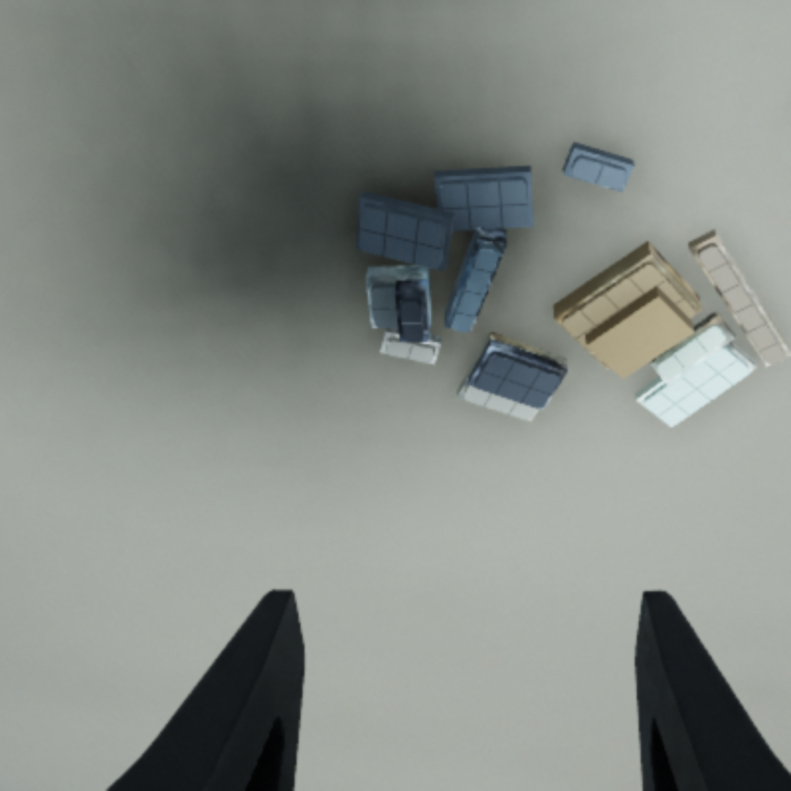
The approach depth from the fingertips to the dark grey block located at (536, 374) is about 15 centimeters.
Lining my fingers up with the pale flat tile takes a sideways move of 7 centimeters right.
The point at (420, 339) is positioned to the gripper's left.
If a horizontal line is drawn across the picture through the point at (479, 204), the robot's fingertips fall below it.
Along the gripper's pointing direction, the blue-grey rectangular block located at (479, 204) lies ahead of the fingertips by 15 centimeters.
